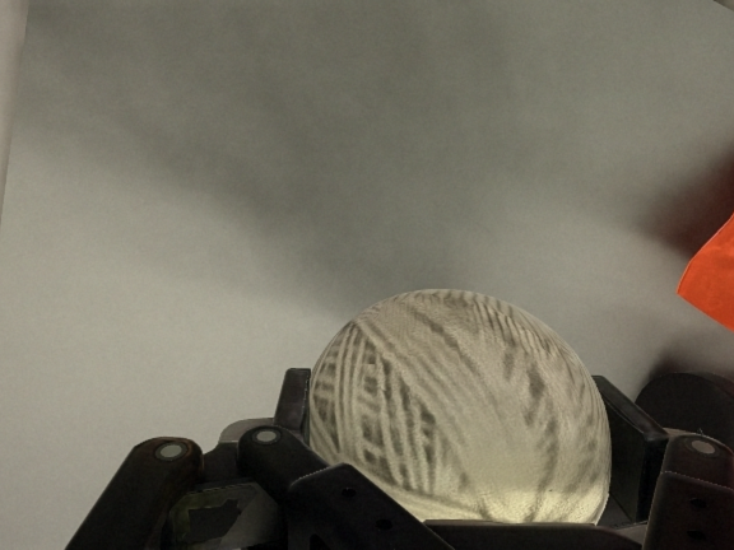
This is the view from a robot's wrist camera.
Query: Need the farther of point (x=460, y=528) and point (x=394, y=318) from the camera.
Result: point (x=394, y=318)
Query: Depth reading at point (x=589, y=516) (mm)?
Result: 136
Query: Find out if point (x=86, y=422) is farther than 500 millimetres from the camera
Write 1 for yes and 0 for no.
Result: 0
